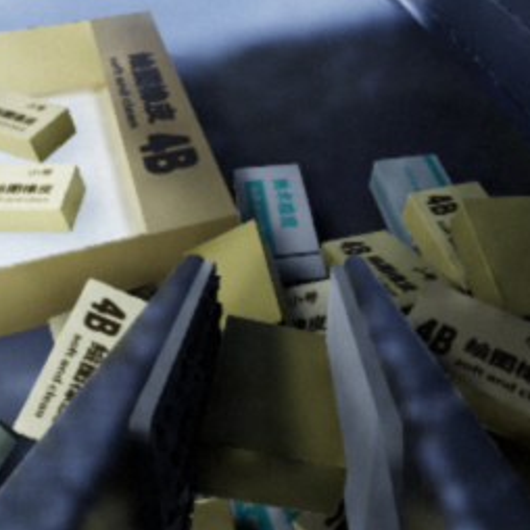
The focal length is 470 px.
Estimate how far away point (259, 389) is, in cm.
7.5
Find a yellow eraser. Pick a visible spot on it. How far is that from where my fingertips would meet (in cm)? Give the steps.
Where the fingertips would meet: at (273, 319), depth ≈ 9.3 cm
Yellow eraser: at (268, 424), depth ≈ 6.8 cm
Forward = object depth - fingertip depth = 6.8 - 9.3 = -2.5 cm
Right of the fingertips ≈ -0.1 cm
Down from the fingertips ≈ 1.6 cm
Total distance = sqrt(forward^2 + right^2 + down^2) = sqrt((-2.5)^2 + (-0.1)^2 + 1.6^2) = 3.0 cm
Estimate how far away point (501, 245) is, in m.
0.110
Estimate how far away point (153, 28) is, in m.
0.182
